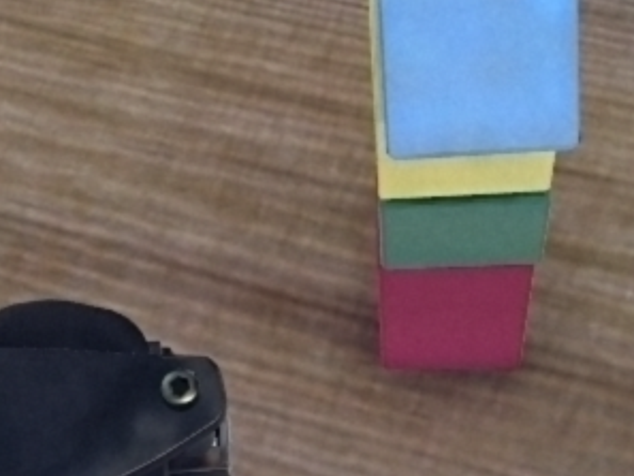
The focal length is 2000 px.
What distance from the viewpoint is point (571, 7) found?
0.30 m

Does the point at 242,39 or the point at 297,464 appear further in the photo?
the point at 242,39

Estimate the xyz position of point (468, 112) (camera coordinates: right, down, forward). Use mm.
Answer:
(23, -19, 305)

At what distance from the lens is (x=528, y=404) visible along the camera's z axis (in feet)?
1.38

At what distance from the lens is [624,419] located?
1.369ft

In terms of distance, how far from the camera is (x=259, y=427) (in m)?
0.42

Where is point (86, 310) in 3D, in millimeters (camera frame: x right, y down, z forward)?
(-33, 10, 286)

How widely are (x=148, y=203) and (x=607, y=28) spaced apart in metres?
0.11

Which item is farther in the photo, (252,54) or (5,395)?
(252,54)

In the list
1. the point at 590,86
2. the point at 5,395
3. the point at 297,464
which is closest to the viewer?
the point at 5,395

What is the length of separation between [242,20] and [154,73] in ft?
0.08

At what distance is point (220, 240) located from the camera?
0.44 metres

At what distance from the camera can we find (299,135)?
0.45 meters

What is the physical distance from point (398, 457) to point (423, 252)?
0.07 metres

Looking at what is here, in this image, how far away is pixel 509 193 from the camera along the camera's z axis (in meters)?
0.34

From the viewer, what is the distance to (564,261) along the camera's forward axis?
1.415 ft

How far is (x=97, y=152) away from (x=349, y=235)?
0.198 feet
